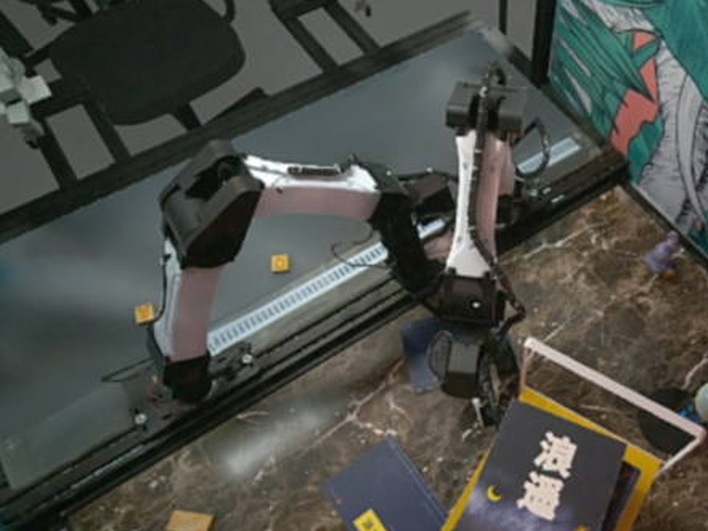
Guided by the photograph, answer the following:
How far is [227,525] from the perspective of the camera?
925 mm

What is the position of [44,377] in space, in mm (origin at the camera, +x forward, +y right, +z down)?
(1125, -486, 191)

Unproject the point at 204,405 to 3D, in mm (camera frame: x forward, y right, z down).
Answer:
(1025, -226, 227)

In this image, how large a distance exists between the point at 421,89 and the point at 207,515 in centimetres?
94.9

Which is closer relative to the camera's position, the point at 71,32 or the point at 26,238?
the point at 26,238

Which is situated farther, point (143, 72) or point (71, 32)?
point (71, 32)

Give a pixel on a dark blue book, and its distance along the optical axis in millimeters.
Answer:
[378, 485], 895 millimeters

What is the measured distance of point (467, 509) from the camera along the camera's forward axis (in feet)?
1.98

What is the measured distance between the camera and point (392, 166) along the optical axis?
4.075 ft

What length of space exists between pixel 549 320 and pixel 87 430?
2.530 ft

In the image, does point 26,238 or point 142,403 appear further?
point 26,238

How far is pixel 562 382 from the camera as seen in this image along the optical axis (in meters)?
0.92

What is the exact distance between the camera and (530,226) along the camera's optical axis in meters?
1.12

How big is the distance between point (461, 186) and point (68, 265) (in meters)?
0.83

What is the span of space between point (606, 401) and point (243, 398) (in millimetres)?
612

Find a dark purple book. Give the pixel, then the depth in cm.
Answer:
(630, 472), 59.2 cm

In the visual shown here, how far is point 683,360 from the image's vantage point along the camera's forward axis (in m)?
0.89

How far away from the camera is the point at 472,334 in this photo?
29.97 inches

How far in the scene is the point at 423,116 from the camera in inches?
51.31
